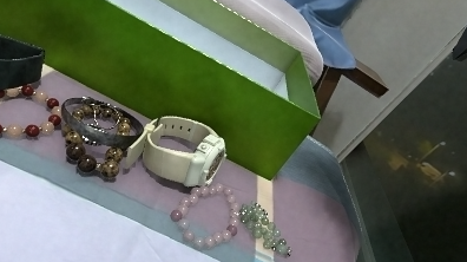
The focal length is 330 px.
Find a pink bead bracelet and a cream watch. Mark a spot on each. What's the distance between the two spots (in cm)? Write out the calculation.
Pink bead bracelet: pixel (217, 238), depth ≈ 21.3 cm
Cream watch: pixel (205, 141), depth ≈ 23.5 cm
Gap across the image ≈ 6.4 cm
Depth gap = 23.5 - 21.3 = 2.2 cm
Total distance = √(gap across the image² + depth gap²) = √(6.4² + 2.2²) = 6.8 cm
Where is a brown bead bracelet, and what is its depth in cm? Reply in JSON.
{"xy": [111, 168], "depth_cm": 20.8}
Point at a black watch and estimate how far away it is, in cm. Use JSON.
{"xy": [12, 57], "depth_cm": 24.3}
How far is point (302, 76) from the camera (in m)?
0.369
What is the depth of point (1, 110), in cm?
21.5
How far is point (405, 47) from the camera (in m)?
1.102
